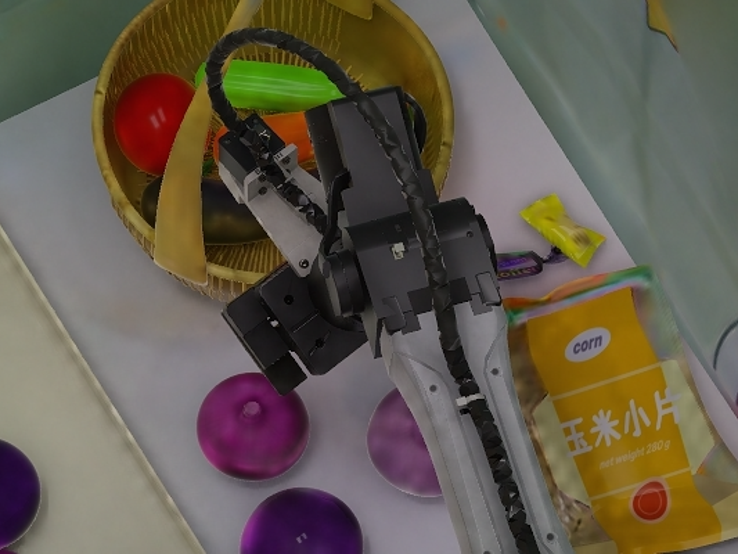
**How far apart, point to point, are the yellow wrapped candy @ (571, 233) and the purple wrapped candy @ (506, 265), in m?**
Roughly 0.05 metres.

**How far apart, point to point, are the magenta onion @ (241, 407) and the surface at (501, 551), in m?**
Roughly 0.48 metres.

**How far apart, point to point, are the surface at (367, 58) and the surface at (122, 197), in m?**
Roughly 0.24 metres.

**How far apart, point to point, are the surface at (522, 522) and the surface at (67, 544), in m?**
Roughly 0.55 metres.

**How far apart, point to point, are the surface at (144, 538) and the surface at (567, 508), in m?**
Roughly 0.28 metres.

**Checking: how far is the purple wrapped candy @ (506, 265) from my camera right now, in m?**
The purple wrapped candy @ (506, 265) sits about 1.85 metres away.

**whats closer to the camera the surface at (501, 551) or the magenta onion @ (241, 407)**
The surface at (501, 551).

